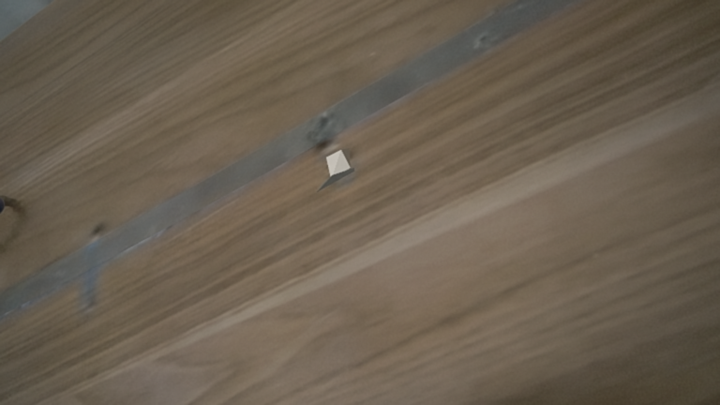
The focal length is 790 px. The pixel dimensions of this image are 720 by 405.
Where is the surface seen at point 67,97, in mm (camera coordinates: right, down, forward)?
(-201, -72, 541)

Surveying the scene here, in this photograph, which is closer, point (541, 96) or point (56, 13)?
point (541, 96)

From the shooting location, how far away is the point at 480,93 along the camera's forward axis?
1.099 feet

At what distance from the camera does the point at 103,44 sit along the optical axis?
1.785 feet

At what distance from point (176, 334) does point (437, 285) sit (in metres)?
0.14

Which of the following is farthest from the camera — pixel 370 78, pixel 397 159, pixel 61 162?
pixel 61 162

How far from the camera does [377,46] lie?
1.261 ft

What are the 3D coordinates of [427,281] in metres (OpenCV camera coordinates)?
(0.026, 0.031, 0.310)

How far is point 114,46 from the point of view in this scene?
0.53 metres

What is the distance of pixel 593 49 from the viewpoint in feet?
1.02

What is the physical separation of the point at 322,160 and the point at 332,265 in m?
0.06

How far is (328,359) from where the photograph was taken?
32.1 cm

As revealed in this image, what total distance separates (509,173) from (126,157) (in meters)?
0.25

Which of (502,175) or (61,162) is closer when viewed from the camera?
(502,175)

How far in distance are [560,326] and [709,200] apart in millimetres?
65

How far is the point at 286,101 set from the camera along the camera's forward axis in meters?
0.41

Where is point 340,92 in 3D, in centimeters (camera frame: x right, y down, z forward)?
(-0.9, -5.4, 38.5)

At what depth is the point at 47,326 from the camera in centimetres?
44.1

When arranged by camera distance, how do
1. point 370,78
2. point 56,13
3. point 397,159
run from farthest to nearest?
point 56,13 > point 370,78 > point 397,159

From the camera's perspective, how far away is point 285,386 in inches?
12.89

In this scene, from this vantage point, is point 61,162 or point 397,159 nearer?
point 397,159

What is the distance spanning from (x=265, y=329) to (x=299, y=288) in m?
0.02

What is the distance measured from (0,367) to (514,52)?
335 mm
